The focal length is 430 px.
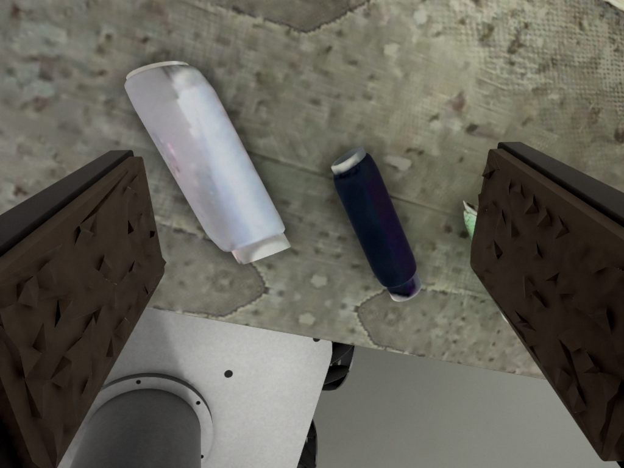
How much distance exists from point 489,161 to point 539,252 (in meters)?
0.023

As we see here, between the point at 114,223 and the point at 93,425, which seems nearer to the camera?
the point at 114,223

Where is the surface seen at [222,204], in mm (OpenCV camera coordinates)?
(-26, -9, 125)

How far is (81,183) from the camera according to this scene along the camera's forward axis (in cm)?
6.2

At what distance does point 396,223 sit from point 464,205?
3.4cm

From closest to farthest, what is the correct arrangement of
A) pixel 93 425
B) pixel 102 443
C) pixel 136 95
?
pixel 136 95, pixel 102 443, pixel 93 425

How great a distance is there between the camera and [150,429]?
0.515 m

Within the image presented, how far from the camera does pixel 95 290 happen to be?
59 mm

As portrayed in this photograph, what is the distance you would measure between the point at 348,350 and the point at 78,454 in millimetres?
453

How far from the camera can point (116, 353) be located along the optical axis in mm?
66

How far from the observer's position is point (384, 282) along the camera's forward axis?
146 millimetres

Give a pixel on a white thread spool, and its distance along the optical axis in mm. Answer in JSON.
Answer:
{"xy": [195, 125], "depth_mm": 119}

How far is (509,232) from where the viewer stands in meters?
0.069

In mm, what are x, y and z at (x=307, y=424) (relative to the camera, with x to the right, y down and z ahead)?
(-7, 302, 686)

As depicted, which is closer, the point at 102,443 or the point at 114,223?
the point at 114,223

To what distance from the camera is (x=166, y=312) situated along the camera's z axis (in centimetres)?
59.4

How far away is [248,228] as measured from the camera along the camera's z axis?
129 millimetres

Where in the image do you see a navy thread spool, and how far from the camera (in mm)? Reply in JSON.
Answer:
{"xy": [366, 208], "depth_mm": 135}

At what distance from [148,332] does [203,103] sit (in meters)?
0.540
